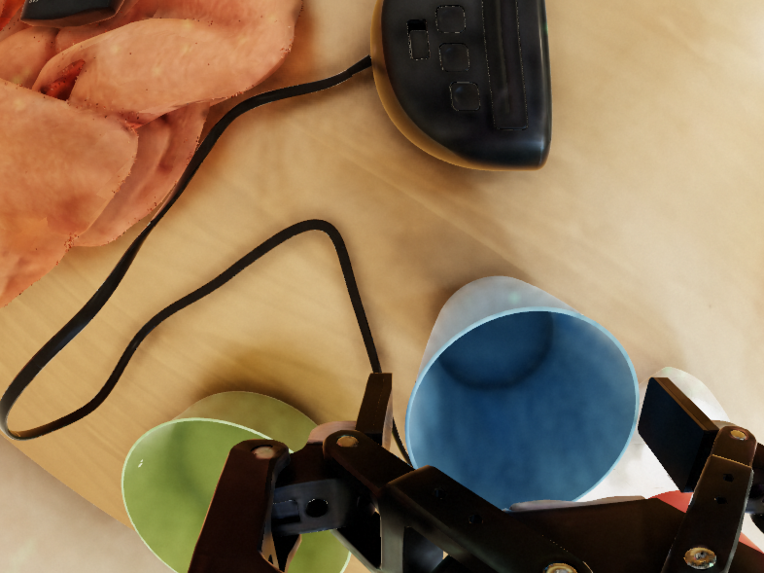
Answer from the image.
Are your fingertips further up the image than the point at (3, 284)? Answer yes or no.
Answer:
no
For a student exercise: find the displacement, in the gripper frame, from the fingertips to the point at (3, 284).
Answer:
220 mm left, 37 mm up, 10 mm forward
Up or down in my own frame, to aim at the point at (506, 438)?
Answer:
down
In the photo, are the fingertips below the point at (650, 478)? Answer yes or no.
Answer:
no
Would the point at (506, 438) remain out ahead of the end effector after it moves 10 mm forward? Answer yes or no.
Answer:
yes
